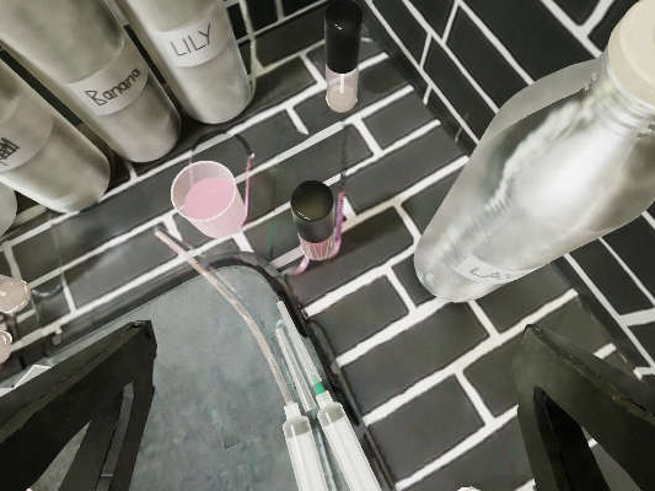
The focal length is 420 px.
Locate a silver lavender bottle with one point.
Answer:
(612, 166)

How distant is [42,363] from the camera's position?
291mm

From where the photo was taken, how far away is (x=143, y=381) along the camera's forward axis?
0.09m

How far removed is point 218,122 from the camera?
0.34m

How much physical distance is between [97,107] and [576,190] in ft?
0.88

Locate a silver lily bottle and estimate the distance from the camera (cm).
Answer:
(208,75), 29.1 cm

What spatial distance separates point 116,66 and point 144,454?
24.7cm

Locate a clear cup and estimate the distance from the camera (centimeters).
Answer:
[208, 194], 30.6 centimeters

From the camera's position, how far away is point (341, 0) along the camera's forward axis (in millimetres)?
269

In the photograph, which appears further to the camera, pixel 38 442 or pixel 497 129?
pixel 497 129

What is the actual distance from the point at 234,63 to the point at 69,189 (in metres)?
0.15

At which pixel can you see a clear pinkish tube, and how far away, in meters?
(167,241), 0.314 meters

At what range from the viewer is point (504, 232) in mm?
173

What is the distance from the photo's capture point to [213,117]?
0.33 meters

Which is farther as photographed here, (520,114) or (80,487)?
(520,114)

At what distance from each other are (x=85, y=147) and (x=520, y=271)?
0.975ft

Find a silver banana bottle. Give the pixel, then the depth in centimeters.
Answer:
(53, 46), 21.5 centimeters

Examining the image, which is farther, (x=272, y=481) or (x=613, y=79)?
(x=272, y=481)

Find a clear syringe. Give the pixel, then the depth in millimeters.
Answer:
[361,469], 254 millimeters

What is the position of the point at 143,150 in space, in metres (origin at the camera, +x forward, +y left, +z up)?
(0.319, 0.142, 0.073)

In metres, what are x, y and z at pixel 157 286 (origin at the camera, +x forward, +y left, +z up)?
(0.304, 0.125, -0.030)

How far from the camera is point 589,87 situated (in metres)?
0.13

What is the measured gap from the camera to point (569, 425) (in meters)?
0.09
